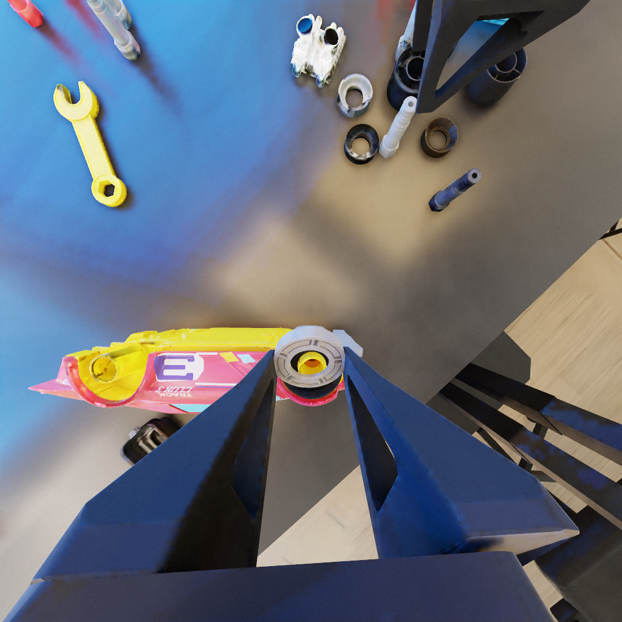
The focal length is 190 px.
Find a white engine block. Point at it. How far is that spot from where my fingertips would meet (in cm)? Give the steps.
Where the fingertips would meet: at (309, 359), depth ~ 10.7 cm
White engine block: at (326, 44), depth ~ 19.8 cm
Ahead = object depth - fingertip depth = 19.8 - 10.7 = 9.1 cm
Right of the fingertips ~ 1.7 cm
Down from the fingertips ~ -30.2 cm
Total distance = sqrt(ahead**2 + right**2 + down**2) = sqrt(9.1**2 + 1.7**2 + (-30.2)**2) = 31.6 cm
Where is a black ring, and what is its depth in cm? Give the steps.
Position in the image: (353, 135)
Edge pixels: (345, 138), (377, 149)
Size in the image = sqrt((377 - 345)**2 + (149 - 138)**2) = 34 px
Physical size ~ 3.8 cm
Distance = focal length * physical size / size in the image = 190 * 3.8 / 34 = 21.2 cm
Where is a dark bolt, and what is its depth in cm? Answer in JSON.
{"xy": [443, 202], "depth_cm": 21.3}
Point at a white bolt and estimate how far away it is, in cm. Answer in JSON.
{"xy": [409, 107], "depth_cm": 17.2}
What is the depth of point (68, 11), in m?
0.213
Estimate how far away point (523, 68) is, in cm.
19.8
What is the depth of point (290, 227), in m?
0.230
